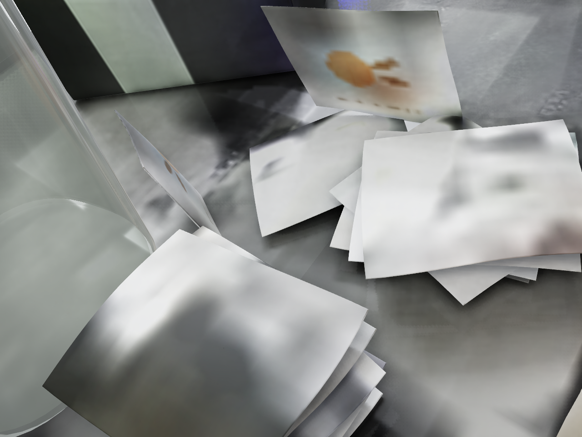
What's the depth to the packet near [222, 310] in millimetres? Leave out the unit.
110
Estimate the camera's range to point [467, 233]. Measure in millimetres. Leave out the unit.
119
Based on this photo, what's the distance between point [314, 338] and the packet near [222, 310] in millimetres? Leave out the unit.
23
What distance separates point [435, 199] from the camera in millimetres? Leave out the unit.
128
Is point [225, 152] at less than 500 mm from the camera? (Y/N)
Y
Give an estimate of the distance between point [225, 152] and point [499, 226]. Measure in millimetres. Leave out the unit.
112
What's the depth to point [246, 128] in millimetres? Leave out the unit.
199
